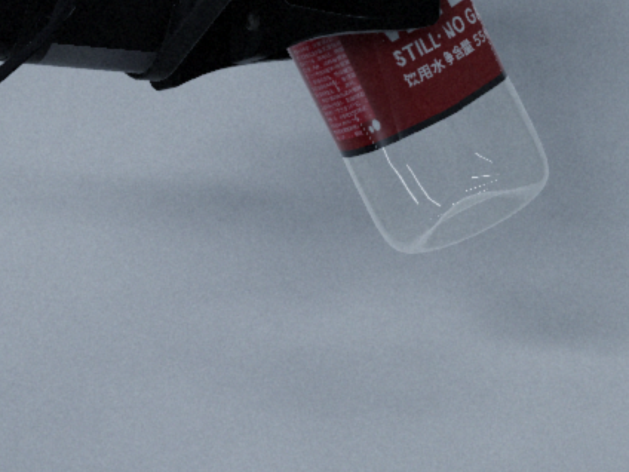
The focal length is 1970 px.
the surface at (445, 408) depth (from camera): 715 mm.
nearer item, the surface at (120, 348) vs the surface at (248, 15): The surface at (248, 15).
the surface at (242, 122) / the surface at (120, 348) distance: 103 mm.
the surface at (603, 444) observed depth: 698 mm.
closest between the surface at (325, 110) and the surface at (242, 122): The surface at (325, 110).
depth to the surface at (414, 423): 715 mm.
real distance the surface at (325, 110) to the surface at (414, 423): 134 mm.
